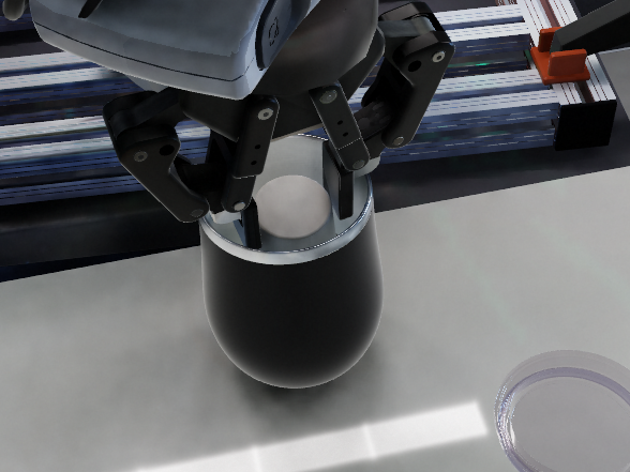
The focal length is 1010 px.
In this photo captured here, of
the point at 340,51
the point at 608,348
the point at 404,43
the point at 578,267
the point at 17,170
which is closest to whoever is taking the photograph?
the point at 340,51

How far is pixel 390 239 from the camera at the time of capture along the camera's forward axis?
1.904 ft

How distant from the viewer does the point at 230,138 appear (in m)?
0.39

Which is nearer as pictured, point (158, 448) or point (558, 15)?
point (158, 448)

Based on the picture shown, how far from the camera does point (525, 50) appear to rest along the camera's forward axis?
73.9 centimetres

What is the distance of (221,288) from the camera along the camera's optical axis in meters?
0.46

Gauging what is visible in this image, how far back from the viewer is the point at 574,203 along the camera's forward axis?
1.946 feet

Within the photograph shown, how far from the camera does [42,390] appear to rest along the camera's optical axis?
0.52m

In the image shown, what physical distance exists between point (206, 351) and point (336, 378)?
72 mm

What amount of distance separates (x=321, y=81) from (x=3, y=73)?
0.45 meters

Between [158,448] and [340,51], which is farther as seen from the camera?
[158,448]

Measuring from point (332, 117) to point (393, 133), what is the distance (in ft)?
0.13

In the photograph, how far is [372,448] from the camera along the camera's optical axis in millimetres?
484

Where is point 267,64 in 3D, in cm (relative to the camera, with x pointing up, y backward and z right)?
(4.6, -27.2, -1.3)

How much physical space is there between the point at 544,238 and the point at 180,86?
352 mm

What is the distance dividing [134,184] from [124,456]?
9.34 inches

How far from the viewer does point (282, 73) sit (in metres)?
0.34

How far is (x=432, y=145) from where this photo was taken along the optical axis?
0.68m

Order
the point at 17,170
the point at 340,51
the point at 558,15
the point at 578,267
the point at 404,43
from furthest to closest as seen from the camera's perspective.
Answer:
the point at 558,15 > the point at 17,170 > the point at 578,267 > the point at 404,43 > the point at 340,51

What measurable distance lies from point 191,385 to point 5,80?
312mm

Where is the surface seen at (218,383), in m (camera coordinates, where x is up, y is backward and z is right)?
(-0.076, -0.515, -0.050)

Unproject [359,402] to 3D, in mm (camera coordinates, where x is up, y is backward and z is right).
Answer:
(-84, -502, 22)

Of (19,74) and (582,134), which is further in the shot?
(19,74)
